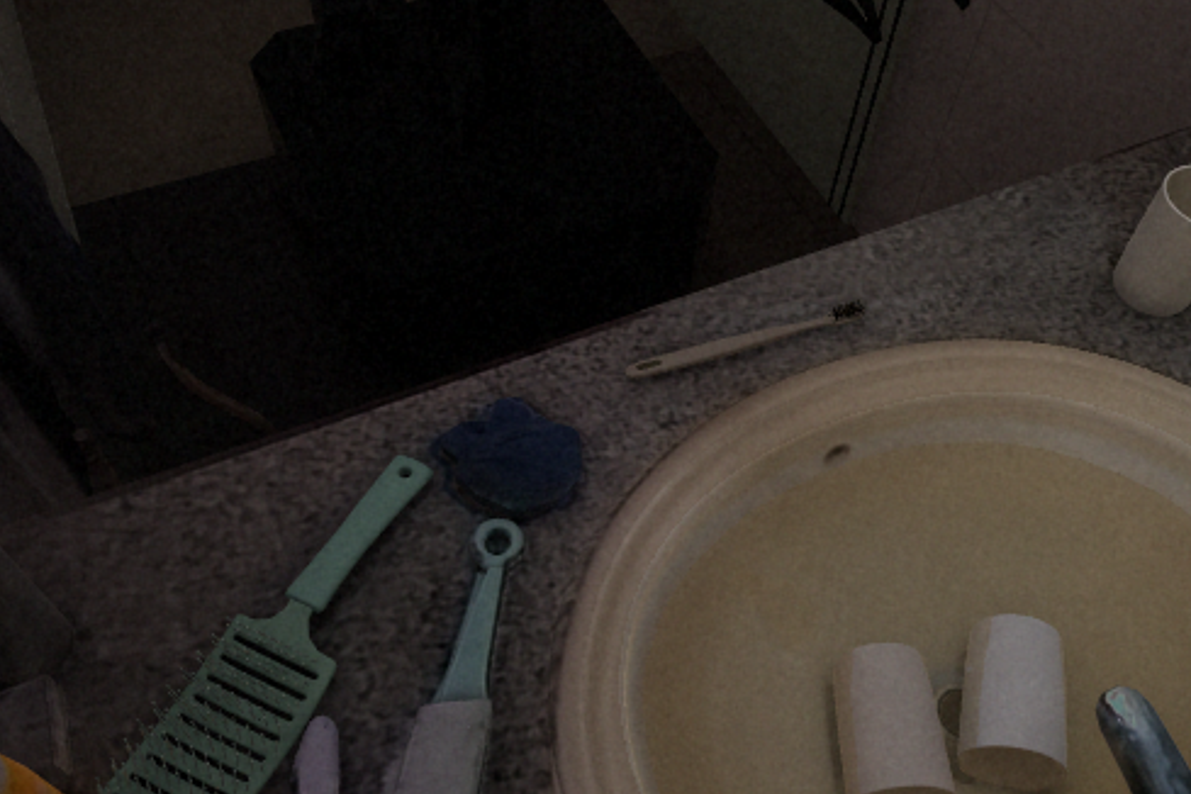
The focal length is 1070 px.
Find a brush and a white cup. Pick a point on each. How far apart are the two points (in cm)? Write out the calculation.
Brush: at (449, 785), depth ≈ 55.0 cm
White cup: at (1011, 709), depth ≈ 64.7 cm
Offset across the image ≈ 32.2 cm
Depth offset = 64.7 − 55.0 = 9.7 cm
Straight-line distance = √(offset across the image² + depth offset²) = √(32.2² + 9.7²) = 33.6 cm
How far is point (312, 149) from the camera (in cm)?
162.5
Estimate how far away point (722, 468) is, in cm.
69.3
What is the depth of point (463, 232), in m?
1.55
